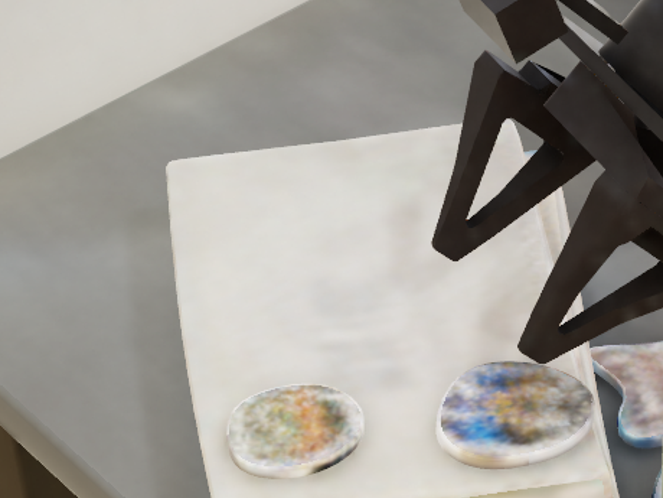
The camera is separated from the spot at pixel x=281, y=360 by 112 centimetres.
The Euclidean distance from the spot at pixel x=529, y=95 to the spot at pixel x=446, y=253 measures 7 centimetres.
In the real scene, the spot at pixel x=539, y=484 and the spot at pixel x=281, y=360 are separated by 13 centimetres, point to point.
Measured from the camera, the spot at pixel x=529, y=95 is 106 centimetres away.
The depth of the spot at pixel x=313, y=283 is 115 centimetres.
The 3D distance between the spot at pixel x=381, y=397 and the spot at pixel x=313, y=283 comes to 8 centimetres.
